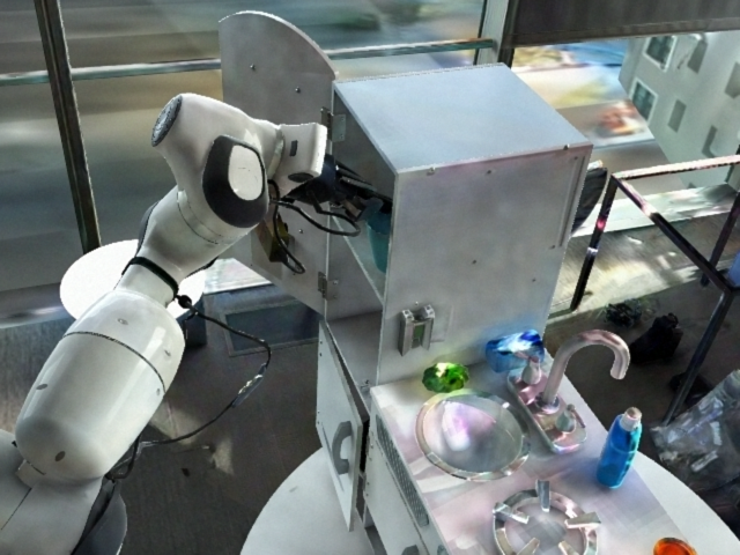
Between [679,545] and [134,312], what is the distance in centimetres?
69.8

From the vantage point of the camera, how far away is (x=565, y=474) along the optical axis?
111.1 cm

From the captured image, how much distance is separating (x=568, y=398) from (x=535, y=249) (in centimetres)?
24.3

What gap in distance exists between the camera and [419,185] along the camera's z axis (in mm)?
1001

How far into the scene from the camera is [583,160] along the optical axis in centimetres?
107.4

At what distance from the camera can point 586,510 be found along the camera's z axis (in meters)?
1.07

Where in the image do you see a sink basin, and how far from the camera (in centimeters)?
[488, 452], 120.4 centimeters

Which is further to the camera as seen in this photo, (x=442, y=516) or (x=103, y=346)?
(x=442, y=516)

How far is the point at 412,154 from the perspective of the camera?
1.01 meters

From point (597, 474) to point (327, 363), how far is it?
20.67 inches

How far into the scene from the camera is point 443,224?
1.06m

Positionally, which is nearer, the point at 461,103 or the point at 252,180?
the point at 252,180

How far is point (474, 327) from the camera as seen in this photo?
1213 mm

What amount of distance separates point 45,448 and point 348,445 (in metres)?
0.73

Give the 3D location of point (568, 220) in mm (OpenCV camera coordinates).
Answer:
(280, -81, 1137)

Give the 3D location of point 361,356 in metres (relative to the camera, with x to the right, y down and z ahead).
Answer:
(-0.015, 0.136, 1.382)

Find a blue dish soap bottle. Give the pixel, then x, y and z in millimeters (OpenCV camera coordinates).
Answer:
[612, 473], at (321, 260, 1068)

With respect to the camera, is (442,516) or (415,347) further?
(415,347)

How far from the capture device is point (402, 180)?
98.8 centimetres
